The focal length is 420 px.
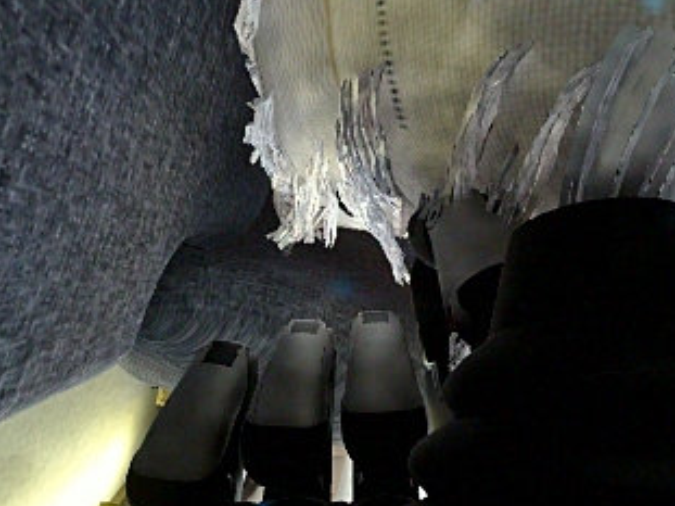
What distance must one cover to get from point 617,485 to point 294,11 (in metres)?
0.13

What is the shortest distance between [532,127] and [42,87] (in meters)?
0.13

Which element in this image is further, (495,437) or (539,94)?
(539,94)

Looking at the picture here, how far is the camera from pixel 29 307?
0.14 metres

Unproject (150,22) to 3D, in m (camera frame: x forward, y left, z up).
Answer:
(0.166, 0.067, 0.083)

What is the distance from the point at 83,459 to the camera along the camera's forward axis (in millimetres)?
1164

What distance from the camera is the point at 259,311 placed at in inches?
10.31

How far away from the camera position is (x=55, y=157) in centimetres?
13.5

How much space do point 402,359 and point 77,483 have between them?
1.45m

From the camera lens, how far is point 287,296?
0.27 meters

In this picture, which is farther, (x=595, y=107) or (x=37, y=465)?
(x=37, y=465)

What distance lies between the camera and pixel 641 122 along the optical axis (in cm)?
4.5

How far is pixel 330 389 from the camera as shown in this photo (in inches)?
3.59

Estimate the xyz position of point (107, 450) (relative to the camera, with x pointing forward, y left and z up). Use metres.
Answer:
(1.315, 0.716, -0.627)

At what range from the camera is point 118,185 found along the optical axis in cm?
17.2

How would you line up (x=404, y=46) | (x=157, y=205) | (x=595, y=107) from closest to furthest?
(x=595, y=107) < (x=404, y=46) < (x=157, y=205)

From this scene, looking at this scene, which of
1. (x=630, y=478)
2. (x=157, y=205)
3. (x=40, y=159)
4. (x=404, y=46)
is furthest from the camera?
(x=157, y=205)

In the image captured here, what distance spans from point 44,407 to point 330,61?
3.628 feet

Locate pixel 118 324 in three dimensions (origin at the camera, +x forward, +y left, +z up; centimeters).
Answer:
(20.4, 10.3, -3.5)

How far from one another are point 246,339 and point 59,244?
5.06 inches

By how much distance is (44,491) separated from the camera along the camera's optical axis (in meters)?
1.00

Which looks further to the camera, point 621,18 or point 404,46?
point 404,46

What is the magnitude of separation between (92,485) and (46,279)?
145.9 centimetres
